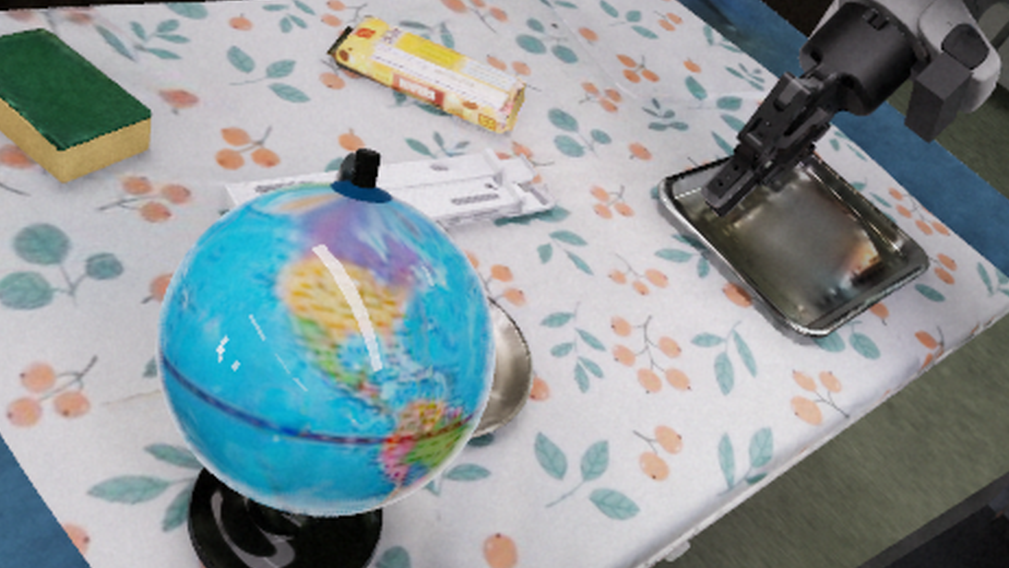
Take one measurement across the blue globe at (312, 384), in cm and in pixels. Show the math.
Real span ~ 12.8 cm
Endpoints: (192, 246), (409, 495)
Span in pixels = sqrt((409 - 192)**2 + (495 - 246)**2) = 330 px
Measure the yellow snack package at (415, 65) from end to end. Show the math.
Real span ~ 18.1 cm
Endpoints: (341, 35), (521, 110)
Span in pixels = sqrt((521 - 341)**2 + (110 - 35)**2) = 195 px
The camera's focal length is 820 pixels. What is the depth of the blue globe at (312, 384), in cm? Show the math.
Depth = focal length * real span / span in pixels = 820 * 12.8 / 330 = 31.8 cm
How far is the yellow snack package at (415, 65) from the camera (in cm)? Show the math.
Depth = focal length * real span / span in pixels = 820 * 18.1 / 195 = 76.1 cm
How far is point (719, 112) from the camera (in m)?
0.925
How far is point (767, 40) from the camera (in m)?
1.093
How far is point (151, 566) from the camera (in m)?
0.427
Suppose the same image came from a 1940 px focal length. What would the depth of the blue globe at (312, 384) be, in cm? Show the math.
Depth = focal length * real span / span in pixels = 1940 * 12.8 / 330 = 75.2 cm
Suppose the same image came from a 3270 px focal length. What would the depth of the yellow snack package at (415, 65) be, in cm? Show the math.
Depth = focal length * real span / span in pixels = 3270 * 18.1 / 195 = 303.5 cm
